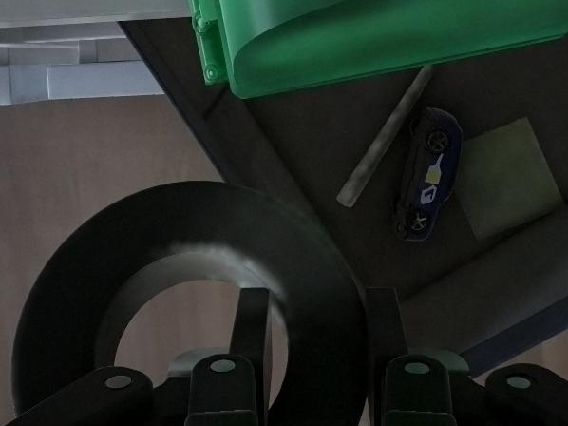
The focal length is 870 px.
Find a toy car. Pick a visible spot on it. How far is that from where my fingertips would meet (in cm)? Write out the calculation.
Where the fingertips would meet: at (316, 328), depth ≈ 20.9 cm
Toy car: at (442, 130), depth ≈ 42.7 cm
Forward = object depth − fingertip depth = 42.7 − 20.9 = 21.8 cm
Right of the fingertips ≈ 6.5 cm
Down from the fingertips ≈ -4.1 cm
Total distance = √(forward² + right² + down²) = √(21.8² + 6.5² + (-4.1)²) = 23.1 cm
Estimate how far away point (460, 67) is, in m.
0.45
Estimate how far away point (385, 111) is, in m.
0.46
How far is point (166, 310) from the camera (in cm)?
89.1
